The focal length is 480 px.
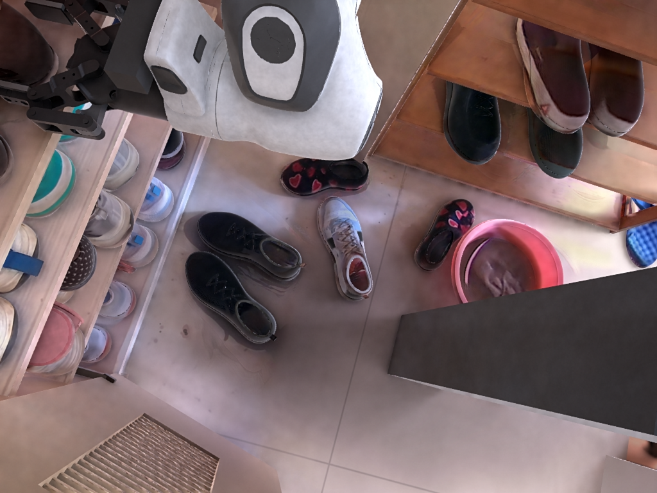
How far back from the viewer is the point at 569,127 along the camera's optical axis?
805 mm

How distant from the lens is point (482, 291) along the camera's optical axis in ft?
3.778

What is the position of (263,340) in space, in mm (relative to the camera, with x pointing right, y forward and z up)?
(-136, 1010, -196)

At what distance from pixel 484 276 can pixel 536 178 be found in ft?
0.981

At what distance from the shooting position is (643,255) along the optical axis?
1245mm

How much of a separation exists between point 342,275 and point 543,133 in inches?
20.18

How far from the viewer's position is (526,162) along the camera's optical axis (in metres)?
1.036

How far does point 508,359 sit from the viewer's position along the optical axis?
61.5 cm

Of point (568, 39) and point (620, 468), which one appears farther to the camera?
point (620, 468)

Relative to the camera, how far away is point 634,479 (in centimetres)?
105.9

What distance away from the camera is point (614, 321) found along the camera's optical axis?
0.450 m

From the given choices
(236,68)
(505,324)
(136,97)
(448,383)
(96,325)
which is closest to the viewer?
(236,68)

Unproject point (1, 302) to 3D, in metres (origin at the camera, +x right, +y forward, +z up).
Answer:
(-0.368, 0.544, -0.063)

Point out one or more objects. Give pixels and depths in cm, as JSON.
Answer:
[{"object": "black shoe", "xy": [226, 232], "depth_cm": 105.1}]

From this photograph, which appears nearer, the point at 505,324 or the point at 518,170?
the point at 505,324

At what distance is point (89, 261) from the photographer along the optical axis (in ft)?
2.173

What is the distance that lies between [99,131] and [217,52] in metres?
0.131

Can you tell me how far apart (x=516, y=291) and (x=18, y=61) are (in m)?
1.072
